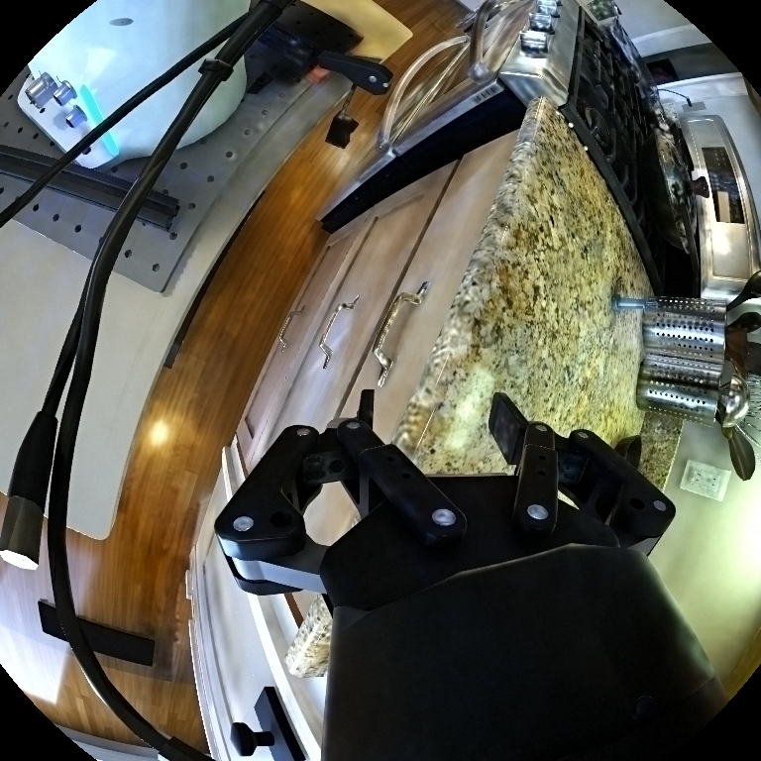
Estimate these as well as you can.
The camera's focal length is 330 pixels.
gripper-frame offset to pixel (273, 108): 12 cm to the left, then 21 cm up, then 11 cm forward
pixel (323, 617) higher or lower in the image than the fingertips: lower
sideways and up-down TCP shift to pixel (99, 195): 21 cm to the left, then 14 cm up
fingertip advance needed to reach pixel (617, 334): 27 cm
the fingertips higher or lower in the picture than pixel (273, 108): lower
